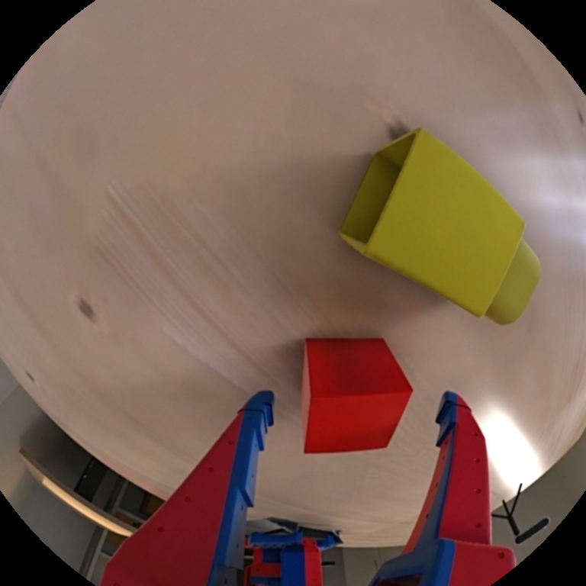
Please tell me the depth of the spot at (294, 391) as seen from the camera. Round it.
10 centimetres
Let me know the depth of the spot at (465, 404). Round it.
6 centimetres
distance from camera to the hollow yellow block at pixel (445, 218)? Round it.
4 centimetres
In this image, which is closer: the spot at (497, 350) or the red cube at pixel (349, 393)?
the red cube at pixel (349, 393)
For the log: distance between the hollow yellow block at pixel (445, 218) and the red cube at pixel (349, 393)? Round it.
5 centimetres
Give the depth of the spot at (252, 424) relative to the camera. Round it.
6 centimetres
